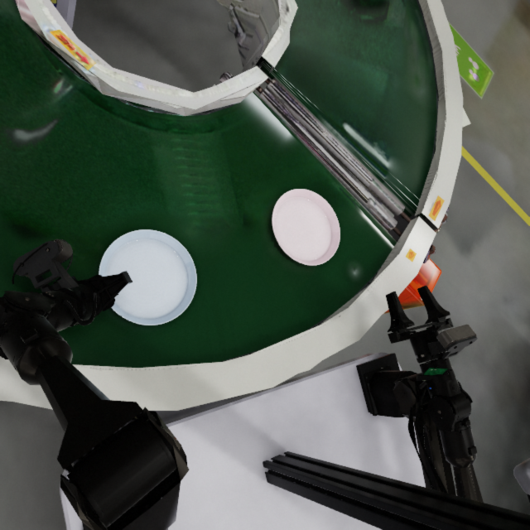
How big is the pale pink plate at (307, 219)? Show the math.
Physical span ≈ 17.9 cm
Edge pixels: (278, 199), (333, 254)
Span in the image = sqrt((333 - 278)^2 + (254 - 199)^2) = 78 px
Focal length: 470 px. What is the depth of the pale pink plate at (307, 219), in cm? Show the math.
Depth = focal length * physical span / span in the image = 470 * 17.9 / 78 = 107.9 cm
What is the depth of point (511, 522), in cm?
48.3
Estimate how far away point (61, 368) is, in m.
0.48
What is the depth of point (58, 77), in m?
0.88
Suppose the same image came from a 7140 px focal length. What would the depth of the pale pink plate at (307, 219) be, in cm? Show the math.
Depth = focal length * physical span / span in the image = 7140 * 17.9 / 78 = 1638.5 cm
